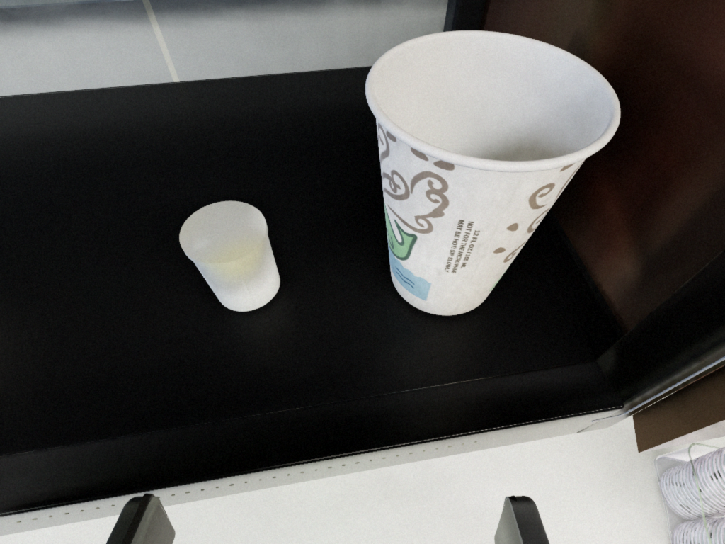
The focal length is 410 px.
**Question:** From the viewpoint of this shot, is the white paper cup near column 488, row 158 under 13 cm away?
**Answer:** No.

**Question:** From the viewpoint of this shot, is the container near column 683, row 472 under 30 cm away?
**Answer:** No.

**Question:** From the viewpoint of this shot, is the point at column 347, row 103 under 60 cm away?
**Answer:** Yes.

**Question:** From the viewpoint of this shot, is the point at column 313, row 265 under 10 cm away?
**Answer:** No.

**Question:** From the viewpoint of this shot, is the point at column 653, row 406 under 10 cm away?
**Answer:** No.

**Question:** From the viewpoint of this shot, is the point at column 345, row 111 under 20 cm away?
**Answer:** No.

